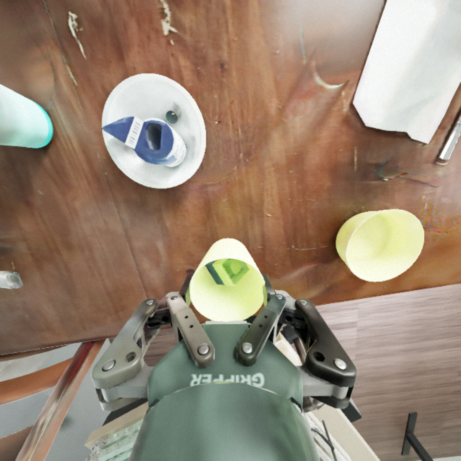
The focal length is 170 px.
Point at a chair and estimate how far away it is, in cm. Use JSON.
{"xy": [45, 428], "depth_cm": 25.5}
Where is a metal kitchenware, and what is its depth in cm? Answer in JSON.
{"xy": [7, 281], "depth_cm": 20.3}
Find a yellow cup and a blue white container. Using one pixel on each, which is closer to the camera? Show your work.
Yellow cup: pixel (220, 310), depth: about 19.1 cm
Blue white container: pixel (158, 134), depth: about 23.4 cm
Comparison: 19.1 < 23.4
Answer: yellow cup
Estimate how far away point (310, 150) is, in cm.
26.7
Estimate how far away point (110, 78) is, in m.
0.24
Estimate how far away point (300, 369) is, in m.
0.10
